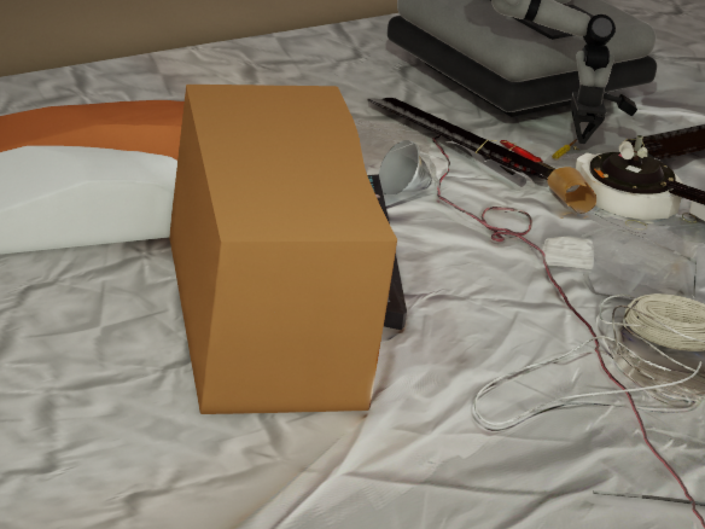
Of the two, the spot at (289, 29) and the brown cardboard box at (292, 236), which one is farther back? the spot at (289, 29)
Tell me if the white wire coil at (683, 330) is beyond 5 ft from the camera. Return a boolean. true
How far back from the lens is the translucent grey cone at (397, 168), in feet? about 13.4 ft
Compute the depth of the spot at (430, 102) in camera coordinates. (in feet) about 14.7 ft
Find how much deeper the clear plastic packaging at (640, 246) is than the spot at (344, 373) in this image. (in feet) about 2.1 ft
